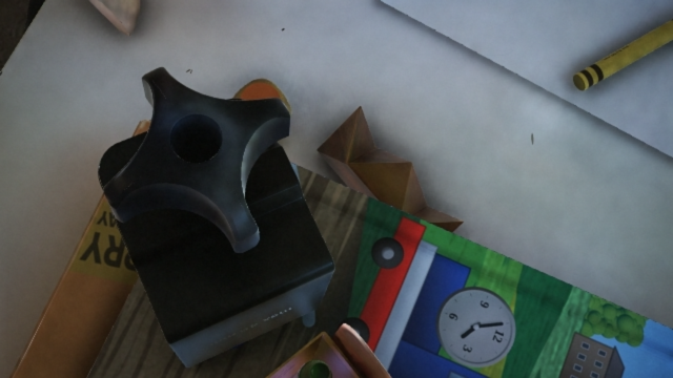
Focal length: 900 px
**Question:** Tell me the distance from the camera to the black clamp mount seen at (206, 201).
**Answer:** 18.9 centimeters

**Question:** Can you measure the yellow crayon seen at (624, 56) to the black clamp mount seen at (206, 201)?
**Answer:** 26.4 centimeters

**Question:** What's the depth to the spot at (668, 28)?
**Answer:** 40.1 centimeters

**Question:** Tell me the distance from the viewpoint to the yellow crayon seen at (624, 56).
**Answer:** 39.5 centimeters

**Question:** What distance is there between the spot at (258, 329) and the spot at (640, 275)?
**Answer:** 18.3 centimeters

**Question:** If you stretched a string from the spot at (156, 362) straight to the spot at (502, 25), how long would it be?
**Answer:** 21.7 centimeters

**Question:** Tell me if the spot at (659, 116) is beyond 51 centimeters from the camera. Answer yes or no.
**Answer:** No

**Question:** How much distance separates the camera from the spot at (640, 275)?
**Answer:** 37.7 centimeters

